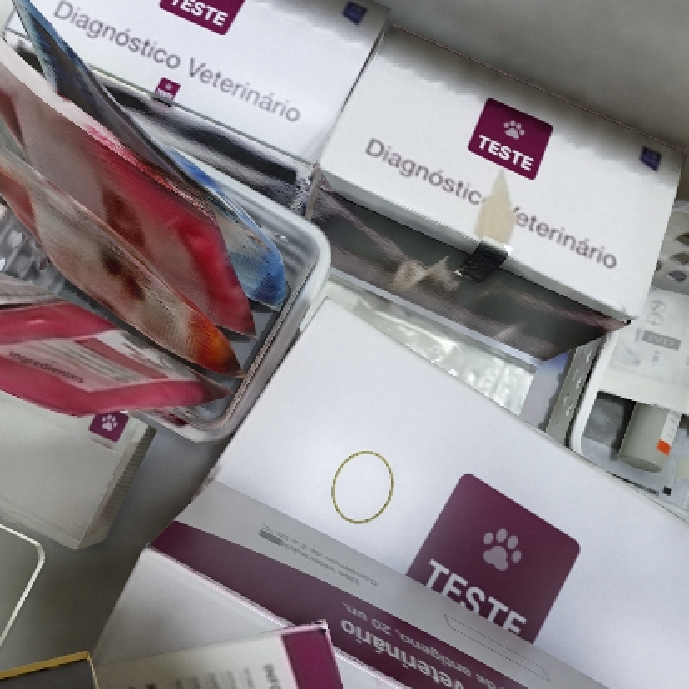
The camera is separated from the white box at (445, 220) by 11.2 inches.
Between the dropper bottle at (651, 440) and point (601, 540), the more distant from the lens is the dropper bottle at (651, 440).
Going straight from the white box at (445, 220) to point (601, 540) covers 6.4 inches.
